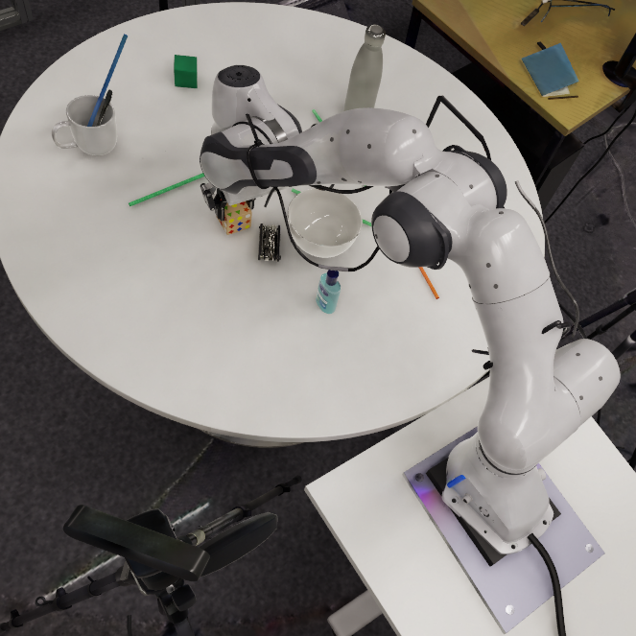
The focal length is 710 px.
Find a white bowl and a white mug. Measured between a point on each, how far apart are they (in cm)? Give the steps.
White bowl: at (332, 236), depth ≈ 154.3 cm
White mug: at (91, 137), depth ≈ 143.8 cm
Offset across the image ≈ 50.6 cm
Depth offset = 154.3 - 143.8 = 10.5 cm
Distance = √(offset across the image² + depth offset²) = √(50.6² + 10.5²) = 51.7 cm
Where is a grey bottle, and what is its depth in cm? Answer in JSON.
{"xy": [372, 61], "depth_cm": 156.3}
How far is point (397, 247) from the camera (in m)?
0.942
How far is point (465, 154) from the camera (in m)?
1.008
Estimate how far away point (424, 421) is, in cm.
139.9
